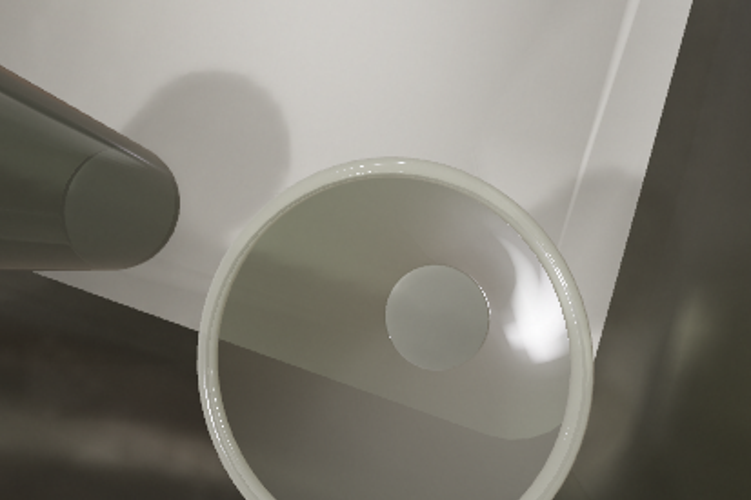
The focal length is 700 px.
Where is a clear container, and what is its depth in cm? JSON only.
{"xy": [375, 428], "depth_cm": 15.2}
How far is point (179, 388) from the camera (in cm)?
21.7
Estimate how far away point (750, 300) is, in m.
0.16
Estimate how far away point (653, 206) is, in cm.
24.4
